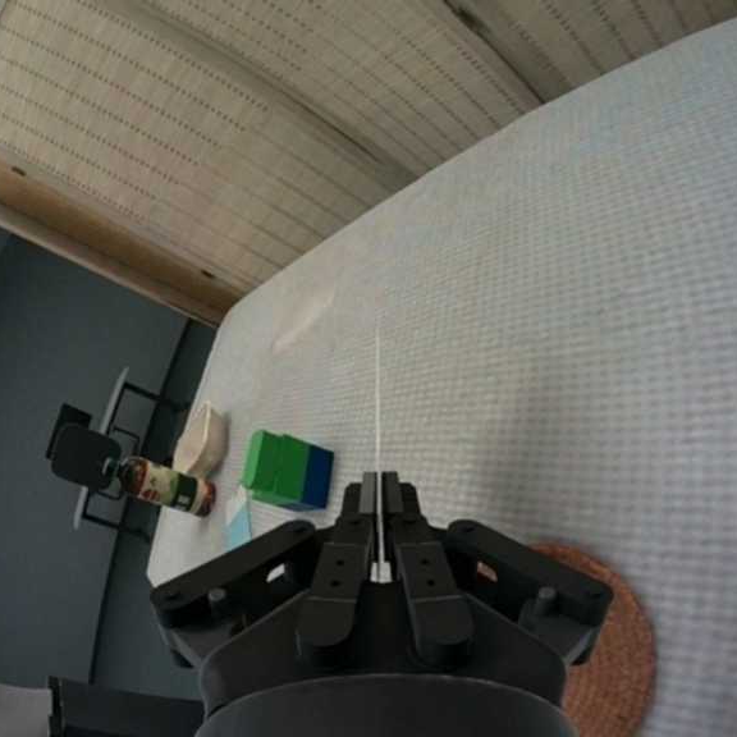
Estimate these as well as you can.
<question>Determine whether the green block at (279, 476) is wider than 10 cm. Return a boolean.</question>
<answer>False</answer>
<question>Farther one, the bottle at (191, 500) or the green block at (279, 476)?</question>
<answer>The bottle.</answer>
